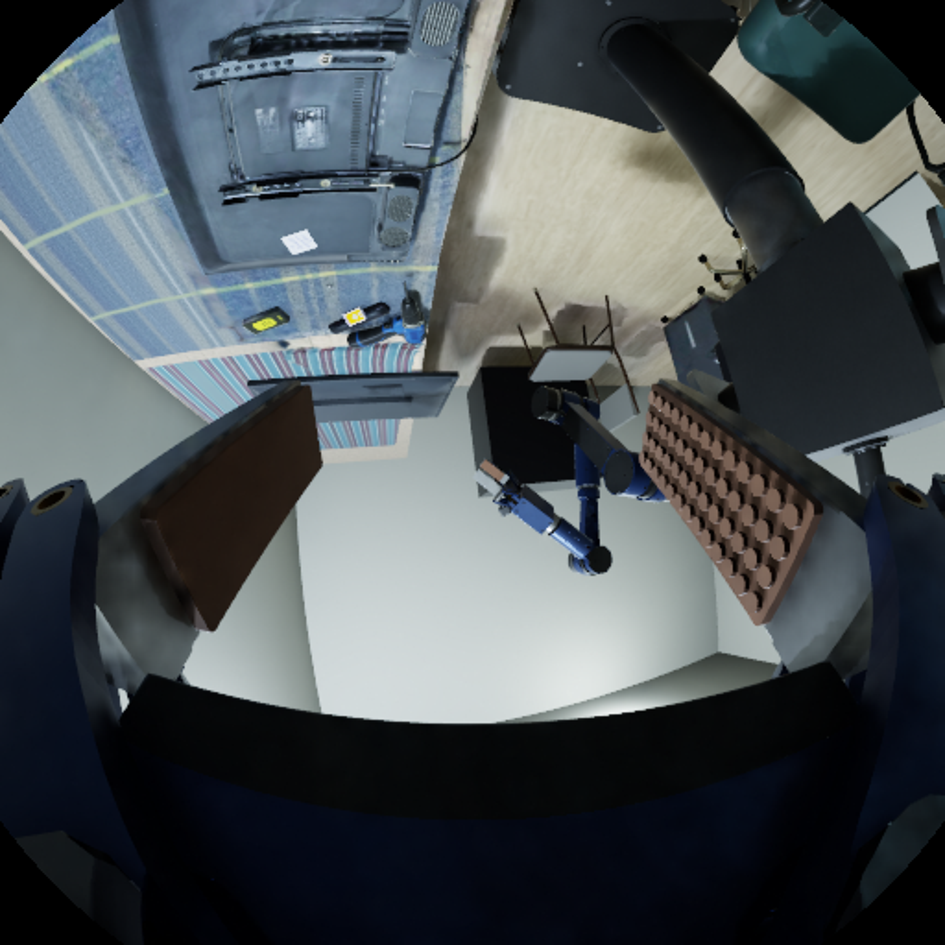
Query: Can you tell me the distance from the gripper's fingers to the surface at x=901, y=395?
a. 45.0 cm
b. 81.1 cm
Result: a
